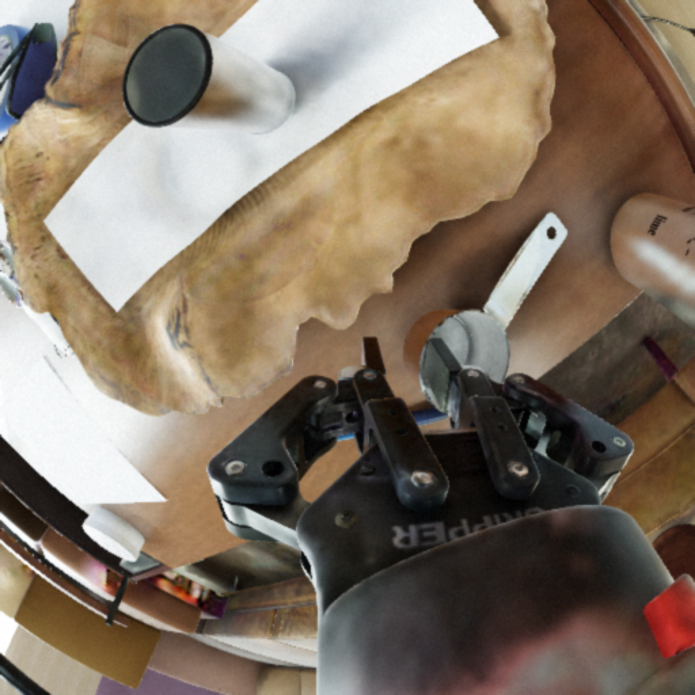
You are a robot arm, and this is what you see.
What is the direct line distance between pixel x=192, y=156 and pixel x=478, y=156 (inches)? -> 5 inches
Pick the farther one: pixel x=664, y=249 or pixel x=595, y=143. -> pixel x=595, y=143
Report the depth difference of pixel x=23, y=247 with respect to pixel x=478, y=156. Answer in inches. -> 1 inch
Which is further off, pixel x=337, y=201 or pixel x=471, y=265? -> pixel x=471, y=265
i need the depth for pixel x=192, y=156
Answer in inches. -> 6 inches
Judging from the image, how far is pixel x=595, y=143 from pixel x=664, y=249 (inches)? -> 3 inches
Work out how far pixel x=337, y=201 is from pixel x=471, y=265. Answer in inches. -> 3 inches
